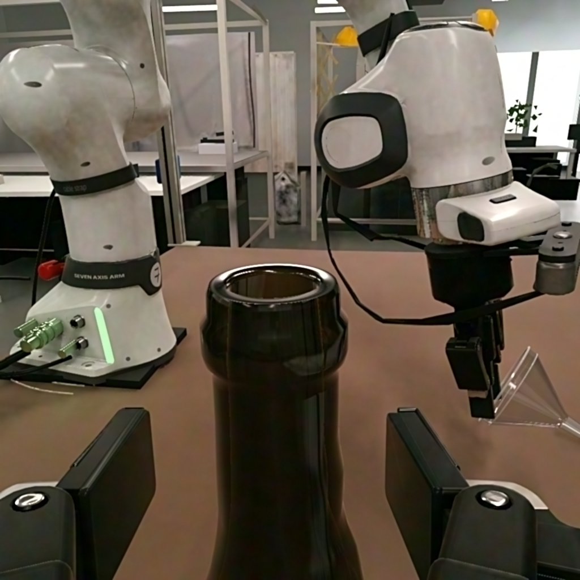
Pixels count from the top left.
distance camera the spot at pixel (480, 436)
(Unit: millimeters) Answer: ~548 millimetres
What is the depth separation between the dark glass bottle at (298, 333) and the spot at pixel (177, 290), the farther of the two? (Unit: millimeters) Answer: ~916 millimetres
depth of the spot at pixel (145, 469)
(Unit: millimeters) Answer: ~118 millimetres
